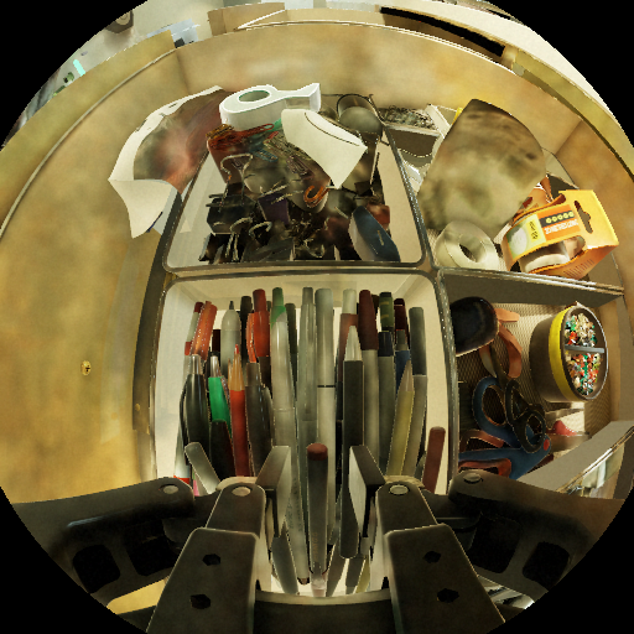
Checking the packing tape holder located at (539, 229) against the yellow pencil located at (398, 453), the one with less depth is the yellow pencil.
The dark grey pen located at (320, 486) has a depth from the camera of 8 cm.
Of the pair the point at (68, 320) and the point at (275, 76), the one farther out is the point at (275, 76).
The distance between the lens and the red pencil located at (234, 389) is 10 cm.
In the real scene, the point at (536, 145) and the red pencil located at (234, 389) are separated by 22 cm, point to point.
The camera is separated from the black pen located at (351, 400) by 11 cm.
